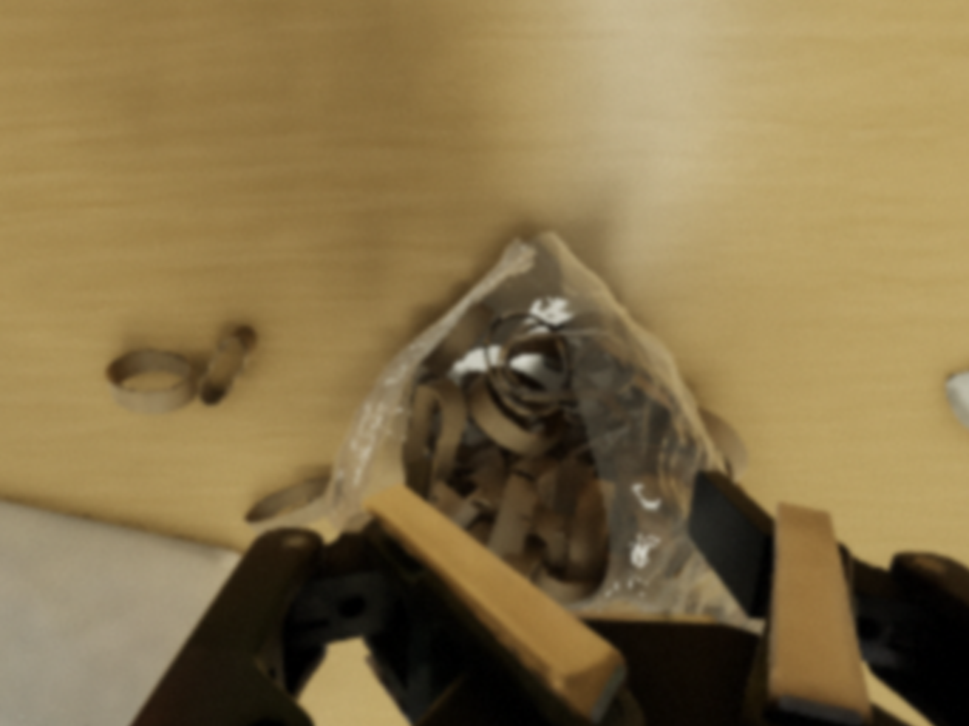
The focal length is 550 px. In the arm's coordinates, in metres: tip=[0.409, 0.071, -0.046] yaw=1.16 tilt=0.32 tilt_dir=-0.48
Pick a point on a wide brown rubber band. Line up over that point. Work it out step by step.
Wide brown rubber band: pixel (483, 412)
Going straight down, the gripper lands at: (546, 398)
Error right in the picture ≈ -0.024 m
Error up in the picture ≈ -0.014 m
Picture right, in the arm's axes = (cos(yaw), sin(yaw)) = (cos(1.16), sin(1.16)) = (0.399, 0.917)
Picture up, in the arm's axes = (-sin(yaw), cos(yaw)) = (-0.917, 0.399)
Move = error right × picture right + error up × picture up = -0.024 × (0.399, 0.917) + (-0.014) × (-0.917, 0.399) = (0.003, -0.028) m
New position = tip + move = (0.409, 0.071) + (0.003, -0.028) = (0.412, 0.043) m
Length of the move = √(0.003² + (-0.028)²) = 0.028 m
Already lined up (within 0.02 m)? 0.028 ≥ 0.02, so no
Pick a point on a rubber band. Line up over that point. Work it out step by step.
Rubber band: pixel (443, 389)
Going straight down, the gripper lands at: (546, 398)
Error right in the picture ≈ -0.040 m
Error up in the picture ≈ -0.009 m
Picture right, in the arm's axes = (cos(yaw), sin(yaw)) = (cos(1.16), sin(1.16)) = (0.399, 0.917)
Picture up, in the arm's axes = (-sin(yaw), cos(yaw)) = (-0.917, 0.399)
Move = error right × picture right + error up × picture up = -0.040 × (0.399, 0.917) + (-0.009) × (-0.917, 0.399) = (-0.008, -0.040) m
New position = tip + move = (0.409, 0.071) + (-0.008, -0.040) = (0.401, 0.031) m
Length of the move = √((-0.008)² + (-0.040)²) = 0.041 m
Already lined up (within 0.02 m)? 0.041 ≥ 0.02, so no
